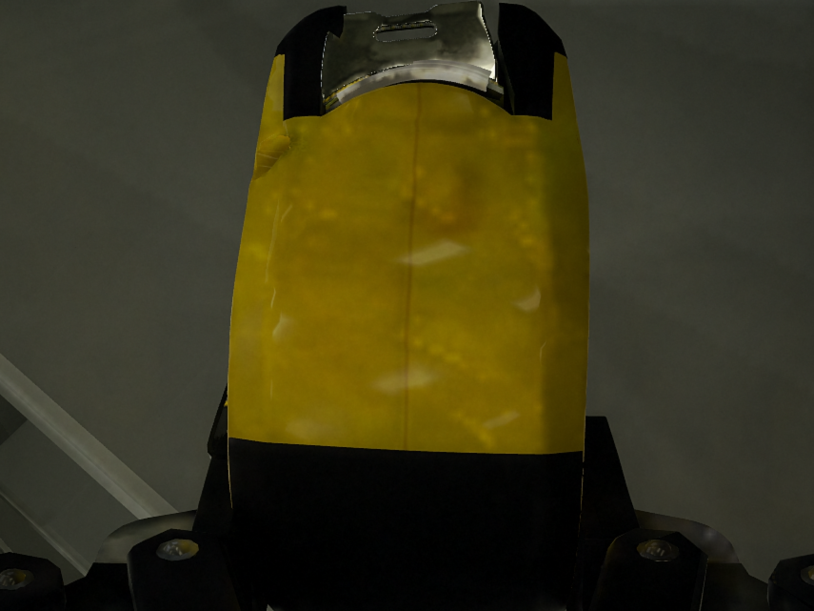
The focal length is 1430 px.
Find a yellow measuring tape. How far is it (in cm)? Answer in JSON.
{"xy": [378, 403], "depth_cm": 17.0}
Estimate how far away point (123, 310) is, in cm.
30.1
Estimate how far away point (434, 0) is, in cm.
33.4
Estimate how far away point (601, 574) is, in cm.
16.6
